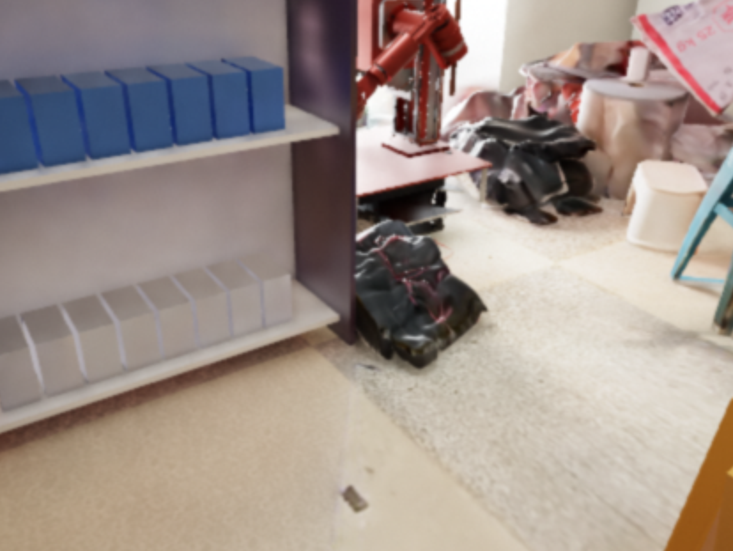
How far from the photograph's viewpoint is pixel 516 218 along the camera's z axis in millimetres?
2572

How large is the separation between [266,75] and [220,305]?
53.3 centimetres

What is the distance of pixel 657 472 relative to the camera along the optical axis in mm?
1417

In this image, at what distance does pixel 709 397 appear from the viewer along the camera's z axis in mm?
1639

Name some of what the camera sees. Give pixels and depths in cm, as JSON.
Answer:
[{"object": "black bag", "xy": [381, 296], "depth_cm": 181.2}, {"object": "blue box", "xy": [25, 130], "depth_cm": 124.9}, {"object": "printed sack", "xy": [714, 52], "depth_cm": 251.0}]

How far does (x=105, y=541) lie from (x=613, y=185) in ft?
7.323

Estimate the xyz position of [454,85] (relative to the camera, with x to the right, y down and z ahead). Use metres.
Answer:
(0.459, -0.992, 3.648)

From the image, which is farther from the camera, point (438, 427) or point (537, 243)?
point (537, 243)

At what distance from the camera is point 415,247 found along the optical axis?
1.957 metres

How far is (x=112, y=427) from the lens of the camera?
1.509 meters

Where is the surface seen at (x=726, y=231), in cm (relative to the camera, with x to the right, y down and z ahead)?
(129.9, -16.0, 251.3)

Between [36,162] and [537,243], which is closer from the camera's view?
[36,162]

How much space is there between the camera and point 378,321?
1.748 metres

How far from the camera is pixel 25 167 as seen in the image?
1.273 m

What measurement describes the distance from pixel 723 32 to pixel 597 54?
18.12 inches

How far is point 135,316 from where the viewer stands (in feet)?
4.995

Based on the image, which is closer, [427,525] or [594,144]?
[427,525]

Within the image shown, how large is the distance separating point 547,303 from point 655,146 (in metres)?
1.041
